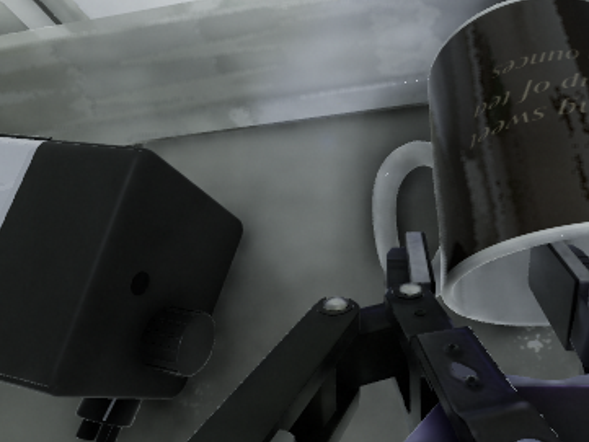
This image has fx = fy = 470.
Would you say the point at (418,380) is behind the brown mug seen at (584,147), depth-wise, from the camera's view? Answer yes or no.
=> no
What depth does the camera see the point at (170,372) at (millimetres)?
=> 198 mm
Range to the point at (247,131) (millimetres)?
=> 289 mm
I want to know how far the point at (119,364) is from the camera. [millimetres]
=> 190 mm
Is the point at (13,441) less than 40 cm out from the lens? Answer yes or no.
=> yes
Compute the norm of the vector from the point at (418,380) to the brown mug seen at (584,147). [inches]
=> 3 in
